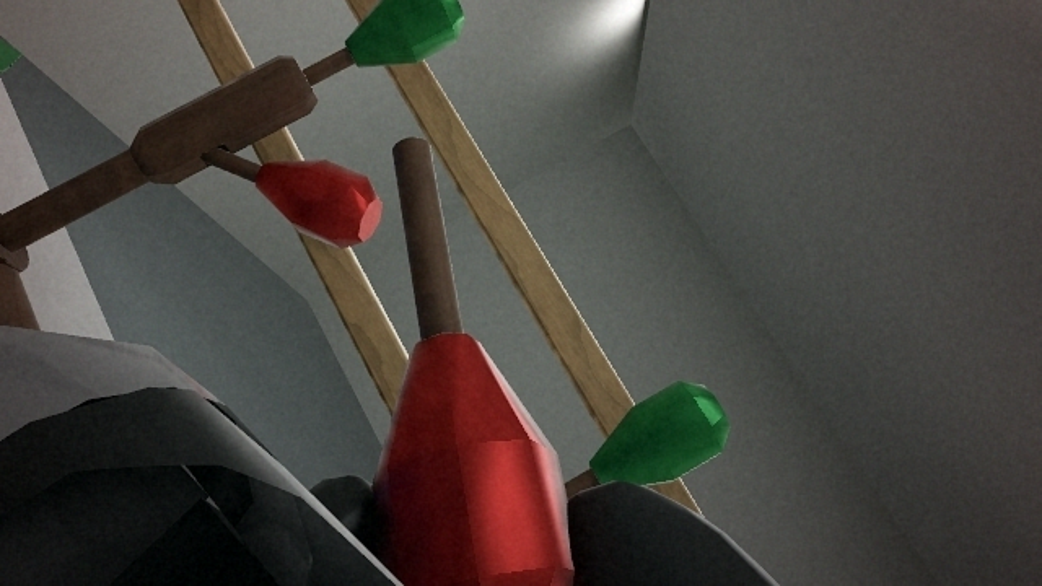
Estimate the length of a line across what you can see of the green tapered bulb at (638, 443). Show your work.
Physical size ~ 1.4 cm
Opposite edges: (623, 417), (662, 483)
Size in pixels = sqrt((662 - 623)**2 + (483 - 417)**2) = 77 px
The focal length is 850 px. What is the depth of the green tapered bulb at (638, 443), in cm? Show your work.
Depth = focal length * physical size / size in pixels = 850 * 1.4 / 77 = 15.5 cm
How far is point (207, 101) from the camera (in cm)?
17.9
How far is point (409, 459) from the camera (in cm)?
6.7
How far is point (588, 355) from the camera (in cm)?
20.5
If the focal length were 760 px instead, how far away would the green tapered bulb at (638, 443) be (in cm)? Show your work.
Depth = focal length * physical size / size in pixels = 760 * 1.4 / 77 = 13.8 cm
